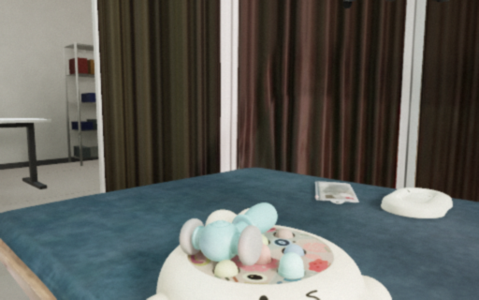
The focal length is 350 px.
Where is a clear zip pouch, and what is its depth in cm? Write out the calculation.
Location: (334, 187)
Edge pixels: (315, 192), (354, 192)
Size in pixels = 354 - 315 = 39 px
Physical size ≈ 8.6 cm
Distance = focal length × physical size / size in pixels = 350 × 8.6 / 39 = 77.2 cm
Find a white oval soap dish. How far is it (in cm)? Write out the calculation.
Location: (402, 206)
Edge pixels: (382, 199), (452, 206)
Size in pixels = √((452 - 382)² + (206 - 199)²) = 70 px
Physical size ≈ 13.3 cm
Distance = focal length × physical size / size in pixels = 350 × 13.3 / 70 = 66.5 cm
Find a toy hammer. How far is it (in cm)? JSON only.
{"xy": [195, 235], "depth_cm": 32.1}
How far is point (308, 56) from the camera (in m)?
1.026
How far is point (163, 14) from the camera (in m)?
1.216
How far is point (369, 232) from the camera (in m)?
0.529
